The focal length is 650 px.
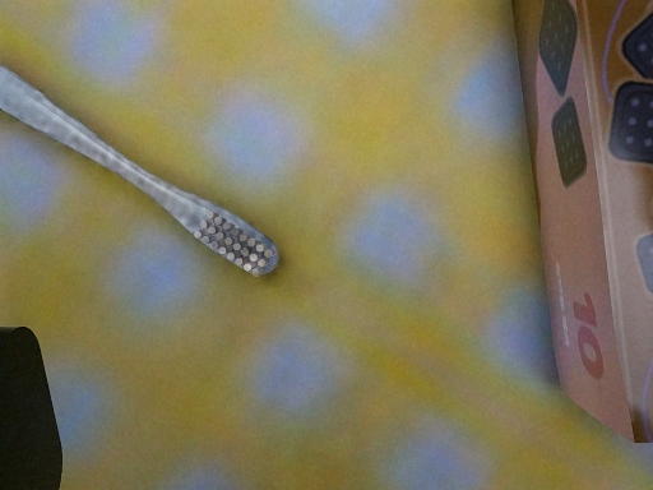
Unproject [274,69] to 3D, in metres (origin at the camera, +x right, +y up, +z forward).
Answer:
(-0.017, 0.056, 0.208)

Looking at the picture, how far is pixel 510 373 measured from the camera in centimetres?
21.1

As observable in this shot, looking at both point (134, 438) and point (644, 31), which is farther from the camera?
point (134, 438)

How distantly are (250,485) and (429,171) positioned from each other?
11.8cm

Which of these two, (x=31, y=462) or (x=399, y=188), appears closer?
(x=31, y=462)

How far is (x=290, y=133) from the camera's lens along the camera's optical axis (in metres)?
0.209

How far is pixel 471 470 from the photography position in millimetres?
213

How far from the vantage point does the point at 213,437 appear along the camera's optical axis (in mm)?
215

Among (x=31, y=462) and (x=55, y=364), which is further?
(x=55, y=364)

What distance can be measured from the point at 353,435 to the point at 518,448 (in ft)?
0.176

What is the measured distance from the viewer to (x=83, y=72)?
210 millimetres

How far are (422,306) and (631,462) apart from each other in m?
0.085

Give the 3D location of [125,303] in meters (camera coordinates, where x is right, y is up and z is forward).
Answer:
(-0.066, -0.019, 0.213)

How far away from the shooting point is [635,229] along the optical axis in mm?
156

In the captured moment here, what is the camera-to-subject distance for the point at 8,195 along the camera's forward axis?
213mm

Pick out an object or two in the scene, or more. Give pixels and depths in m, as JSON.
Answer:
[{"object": "toothbrush", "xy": [55, 121], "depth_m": 0.205}]

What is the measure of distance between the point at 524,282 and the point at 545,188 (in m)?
0.032

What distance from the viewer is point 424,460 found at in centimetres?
21.3
